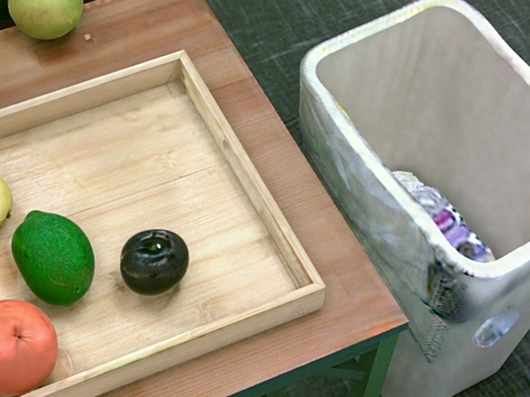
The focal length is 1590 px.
Q1. Would you mind estimating how wide the green lime is? I need it in m.
A1. To fit around the green lime, the fingers should spread 0.06 m.

Q2. Not the length, the width: how wide is the black plum? I need it in m.
A2. The physical width of the black plum comes out to 0.06 m.

